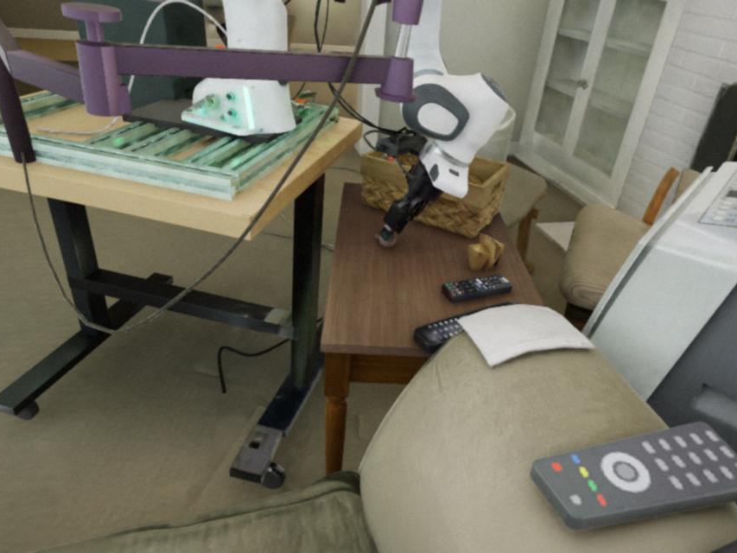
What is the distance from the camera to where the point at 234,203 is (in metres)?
0.84

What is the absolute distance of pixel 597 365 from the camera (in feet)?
1.94

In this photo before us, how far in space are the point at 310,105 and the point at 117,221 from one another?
1.47 meters

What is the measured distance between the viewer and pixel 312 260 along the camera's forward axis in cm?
116.9

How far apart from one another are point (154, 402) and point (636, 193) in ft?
7.63

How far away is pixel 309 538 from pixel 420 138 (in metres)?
0.70

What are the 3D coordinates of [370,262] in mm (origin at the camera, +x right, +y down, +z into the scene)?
(4, -28, 1010)

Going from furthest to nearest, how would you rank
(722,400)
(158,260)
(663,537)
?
(158,260), (722,400), (663,537)

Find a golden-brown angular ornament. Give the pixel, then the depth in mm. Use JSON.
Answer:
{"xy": [479, 257], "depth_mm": 980}

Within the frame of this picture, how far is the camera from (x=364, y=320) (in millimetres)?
846

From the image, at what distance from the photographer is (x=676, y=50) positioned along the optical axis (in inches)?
86.80

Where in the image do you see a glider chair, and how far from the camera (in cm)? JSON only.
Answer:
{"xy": [686, 181], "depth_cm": 146.9}

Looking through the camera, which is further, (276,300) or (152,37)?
(276,300)

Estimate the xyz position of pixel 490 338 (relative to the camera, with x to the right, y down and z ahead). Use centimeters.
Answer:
(15.1, 7.6, 62.6)

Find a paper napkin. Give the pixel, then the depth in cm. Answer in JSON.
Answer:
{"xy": [520, 331], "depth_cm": 62.4}

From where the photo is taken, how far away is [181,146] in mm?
1015

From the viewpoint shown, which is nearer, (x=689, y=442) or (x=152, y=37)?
(x=689, y=442)

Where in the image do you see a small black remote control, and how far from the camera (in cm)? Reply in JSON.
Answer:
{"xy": [466, 286], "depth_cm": 92.0}

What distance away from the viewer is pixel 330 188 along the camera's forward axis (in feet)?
9.24

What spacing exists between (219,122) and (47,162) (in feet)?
0.99

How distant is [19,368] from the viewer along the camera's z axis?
152.8cm
